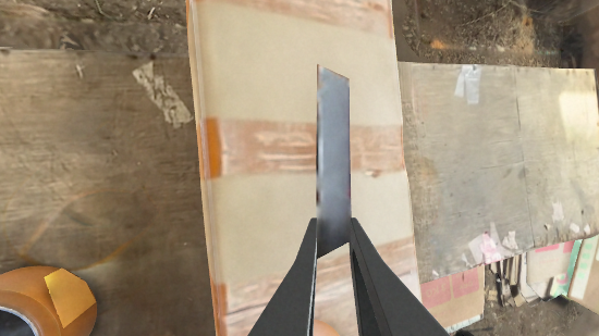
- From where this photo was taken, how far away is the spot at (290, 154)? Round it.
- 17 centimeters
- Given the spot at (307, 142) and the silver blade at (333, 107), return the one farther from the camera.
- The spot at (307, 142)
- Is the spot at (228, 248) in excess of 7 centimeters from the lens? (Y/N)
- Y
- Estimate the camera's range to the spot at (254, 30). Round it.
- 17 centimeters
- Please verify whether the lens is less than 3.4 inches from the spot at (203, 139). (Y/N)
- N
